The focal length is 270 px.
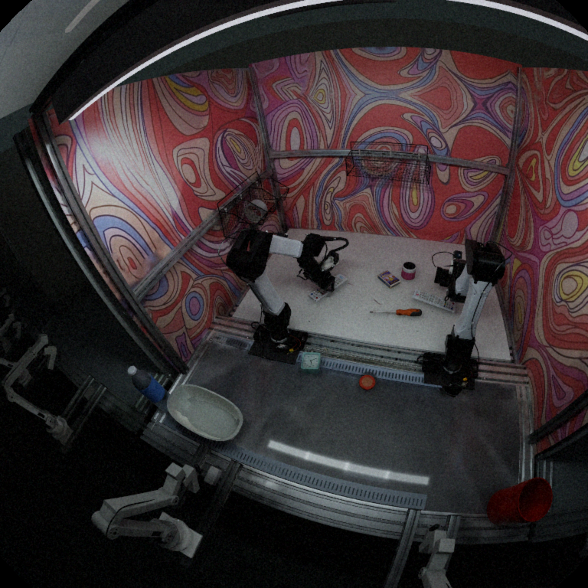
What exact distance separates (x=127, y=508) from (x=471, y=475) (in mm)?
823

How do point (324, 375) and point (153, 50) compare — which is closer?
point (153, 50)

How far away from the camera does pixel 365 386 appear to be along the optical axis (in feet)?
2.566

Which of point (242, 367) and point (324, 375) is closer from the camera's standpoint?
point (324, 375)

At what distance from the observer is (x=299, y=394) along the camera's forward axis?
809 millimetres

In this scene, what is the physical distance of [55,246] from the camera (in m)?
1.298

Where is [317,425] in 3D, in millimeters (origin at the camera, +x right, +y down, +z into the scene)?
(68, 382, 725)

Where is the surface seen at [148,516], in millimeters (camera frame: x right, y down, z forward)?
(-858, 1316, 1058)

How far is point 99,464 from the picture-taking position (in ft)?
4.256

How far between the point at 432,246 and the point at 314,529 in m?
1.551

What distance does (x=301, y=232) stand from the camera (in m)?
1.505

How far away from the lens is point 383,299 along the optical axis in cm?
103.7

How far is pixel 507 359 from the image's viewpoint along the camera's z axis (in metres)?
0.726

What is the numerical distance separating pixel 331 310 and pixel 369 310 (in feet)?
0.486

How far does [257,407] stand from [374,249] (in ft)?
2.984

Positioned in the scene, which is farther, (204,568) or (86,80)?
(204,568)

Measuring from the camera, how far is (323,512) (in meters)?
0.534

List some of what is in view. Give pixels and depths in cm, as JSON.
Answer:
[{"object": "red cylindrical container", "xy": [502, 506], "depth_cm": 36.3}, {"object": "mint green alarm clock", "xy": [315, 360], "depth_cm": 86.1}, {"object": "white remote control", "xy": [426, 298], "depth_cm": 97.6}, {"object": "oval dish", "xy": [219, 416], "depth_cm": 78.2}]
